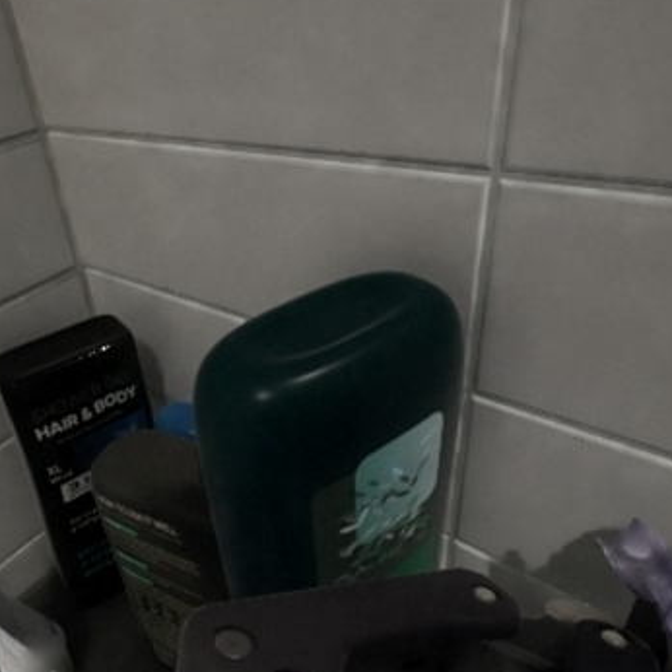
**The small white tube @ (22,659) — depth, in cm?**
25.2

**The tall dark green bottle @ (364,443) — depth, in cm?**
15.1

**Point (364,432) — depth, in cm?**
14.9

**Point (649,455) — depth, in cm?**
18.8

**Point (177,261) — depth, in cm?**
26.3

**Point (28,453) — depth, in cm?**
25.9

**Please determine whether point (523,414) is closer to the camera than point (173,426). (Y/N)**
Y

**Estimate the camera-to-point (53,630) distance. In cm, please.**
27.8

